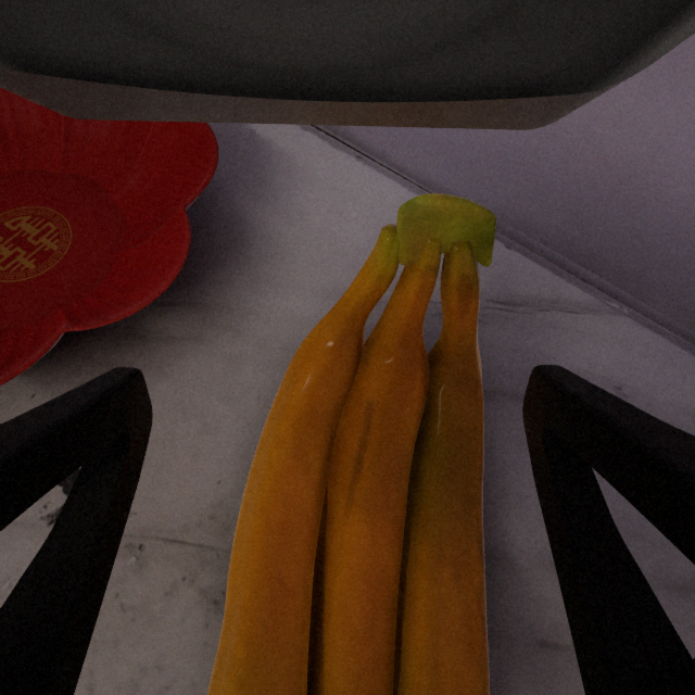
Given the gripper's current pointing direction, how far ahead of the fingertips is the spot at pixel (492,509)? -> Along the gripper's pointing direction, the spot at pixel (492,509) lies ahead of the fingertips by 69 millimeters.
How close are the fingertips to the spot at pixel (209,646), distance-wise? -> The straight-line distance between the gripper tips and the spot at pixel (209,646) is 167 millimeters.
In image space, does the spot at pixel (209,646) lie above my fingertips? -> No.
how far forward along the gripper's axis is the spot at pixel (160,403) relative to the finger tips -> To be level with the spot at pixel (160,403), the gripper must still advance 114 millimeters.
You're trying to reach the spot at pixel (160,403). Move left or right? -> Aligning the TCP with the spot at pixel (160,403) requires a shift to the left.
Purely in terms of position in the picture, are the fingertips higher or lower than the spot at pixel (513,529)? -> In the picture, the fingertips appear higher than the spot at pixel (513,529).
